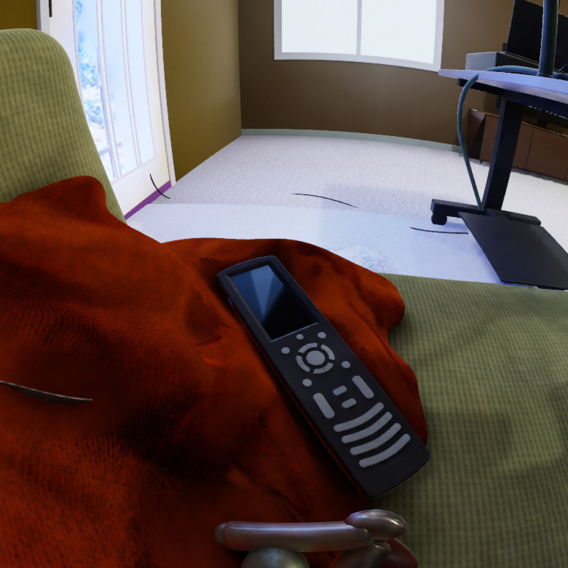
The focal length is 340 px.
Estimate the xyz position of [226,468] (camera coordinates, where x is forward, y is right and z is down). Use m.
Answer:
(0.164, -0.032, 0.099)

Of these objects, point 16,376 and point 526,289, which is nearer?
point 16,376

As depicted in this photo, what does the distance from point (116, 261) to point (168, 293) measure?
3.5 cm

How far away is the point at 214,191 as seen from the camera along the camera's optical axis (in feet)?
5.945

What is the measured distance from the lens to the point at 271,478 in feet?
0.558

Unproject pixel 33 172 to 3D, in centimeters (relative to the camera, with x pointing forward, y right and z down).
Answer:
(22.0, -20.6, -9.3)

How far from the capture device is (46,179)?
0.771 ft

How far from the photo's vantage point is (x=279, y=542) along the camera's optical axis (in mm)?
107

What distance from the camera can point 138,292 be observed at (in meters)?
0.179

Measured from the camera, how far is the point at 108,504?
0.101m

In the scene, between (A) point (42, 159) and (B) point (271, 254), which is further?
(B) point (271, 254)

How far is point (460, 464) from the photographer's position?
203 millimetres

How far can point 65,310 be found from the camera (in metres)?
0.137

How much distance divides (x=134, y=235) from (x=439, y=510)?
266mm

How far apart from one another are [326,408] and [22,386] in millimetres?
168

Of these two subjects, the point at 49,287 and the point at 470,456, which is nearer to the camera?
the point at 49,287

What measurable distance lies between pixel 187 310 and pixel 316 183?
182.3 cm
